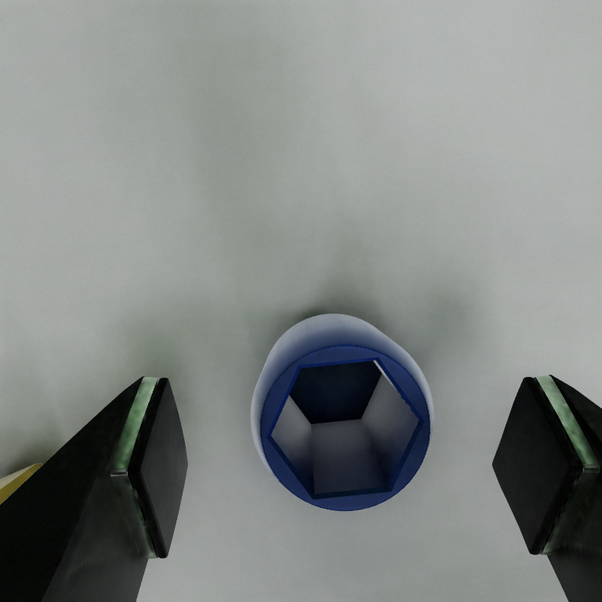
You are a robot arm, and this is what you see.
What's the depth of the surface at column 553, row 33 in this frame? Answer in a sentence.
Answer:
Its depth is about 0.141 metres.
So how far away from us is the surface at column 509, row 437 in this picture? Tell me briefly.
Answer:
0.096 metres, roughly.
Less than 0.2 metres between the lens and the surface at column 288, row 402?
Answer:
Yes
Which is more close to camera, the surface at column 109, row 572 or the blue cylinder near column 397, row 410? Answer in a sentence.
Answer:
It looks like the surface at column 109, row 572 is nearer.
